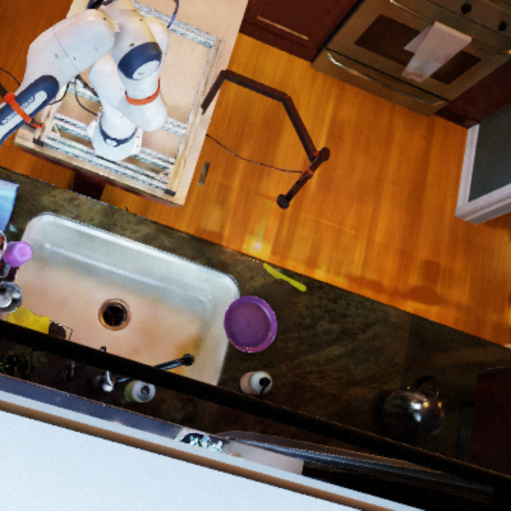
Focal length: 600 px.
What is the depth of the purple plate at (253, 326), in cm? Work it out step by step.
Actual size ≈ 18.2 cm
Edges: (250, 296), (250, 352)
Size in the image = 352 - 296 = 56 px
Depth = focal length × actual size / size in the image = 600 × 18.2 / 56 = 195.0 cm
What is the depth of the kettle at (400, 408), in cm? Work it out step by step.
Actual size ≈ 22.3 cm
Edges: (375, 411), (443, 405)
Size in the image = √((443 - 375)² + (411 - 405)²) = 68 px
Depth = focal length × actual size / size in the image = 600 × 22.3 / 68 = 196.8 cm
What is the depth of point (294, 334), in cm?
200.8
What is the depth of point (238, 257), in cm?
202.0
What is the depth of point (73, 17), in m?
1.278
